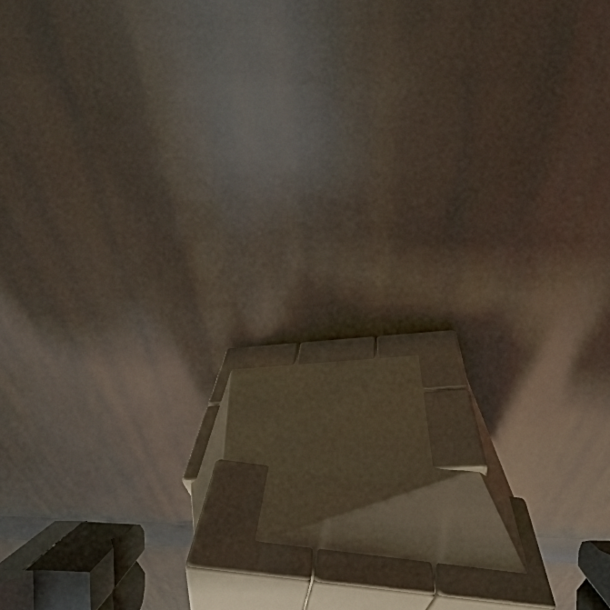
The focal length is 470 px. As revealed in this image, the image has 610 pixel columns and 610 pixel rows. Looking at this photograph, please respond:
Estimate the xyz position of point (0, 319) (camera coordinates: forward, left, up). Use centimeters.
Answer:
(11.7, 7.2, -0.4)

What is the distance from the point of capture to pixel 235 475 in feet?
0.255

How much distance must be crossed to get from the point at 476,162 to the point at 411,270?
25mm

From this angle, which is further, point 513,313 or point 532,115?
point 513,313

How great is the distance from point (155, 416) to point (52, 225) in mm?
60

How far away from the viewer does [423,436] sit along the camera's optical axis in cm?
8.2

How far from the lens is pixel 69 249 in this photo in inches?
4.03

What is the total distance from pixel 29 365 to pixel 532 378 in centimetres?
12.8

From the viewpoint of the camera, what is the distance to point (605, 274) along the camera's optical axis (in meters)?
0.092

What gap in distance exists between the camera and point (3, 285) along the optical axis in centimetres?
11.0

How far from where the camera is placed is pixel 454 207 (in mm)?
87

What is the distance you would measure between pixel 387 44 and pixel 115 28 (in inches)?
1.67

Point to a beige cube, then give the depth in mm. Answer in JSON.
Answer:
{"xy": [313, 535], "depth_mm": 70}

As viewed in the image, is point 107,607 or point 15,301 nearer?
point 107,607

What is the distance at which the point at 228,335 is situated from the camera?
11.3 cm

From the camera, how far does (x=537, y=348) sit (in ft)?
0.345

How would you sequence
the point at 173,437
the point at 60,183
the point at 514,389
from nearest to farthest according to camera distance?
the point at 60,183, the point at 514,389, the point at 173,437

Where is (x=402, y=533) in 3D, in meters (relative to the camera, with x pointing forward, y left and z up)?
(0.071, -0.015, -0.036)
